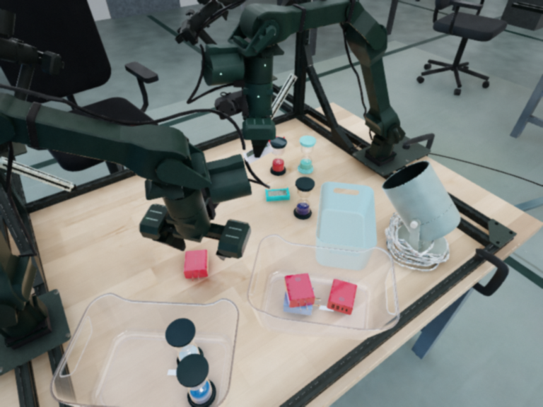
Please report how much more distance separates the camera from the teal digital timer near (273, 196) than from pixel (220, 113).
39.3 centimeters.
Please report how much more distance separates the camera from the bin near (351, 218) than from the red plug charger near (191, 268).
14.2 centimeters.
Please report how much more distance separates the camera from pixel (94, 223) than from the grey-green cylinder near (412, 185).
17.7 centimeters.
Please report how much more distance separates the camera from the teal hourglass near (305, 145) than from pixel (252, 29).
35.2 centimeters.
